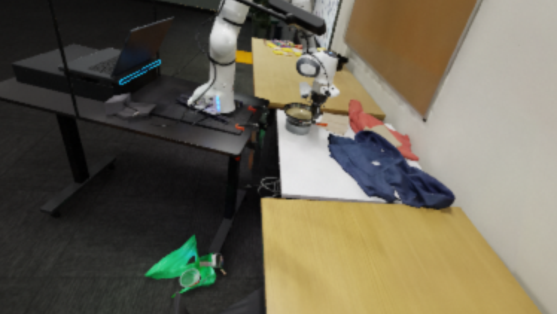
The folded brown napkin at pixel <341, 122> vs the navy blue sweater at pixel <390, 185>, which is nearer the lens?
navy blue sweater
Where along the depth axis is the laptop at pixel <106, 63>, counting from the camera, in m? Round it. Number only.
1.5
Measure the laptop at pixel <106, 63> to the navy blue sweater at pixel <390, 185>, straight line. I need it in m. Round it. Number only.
1.4
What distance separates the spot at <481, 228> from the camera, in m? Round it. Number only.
1.2
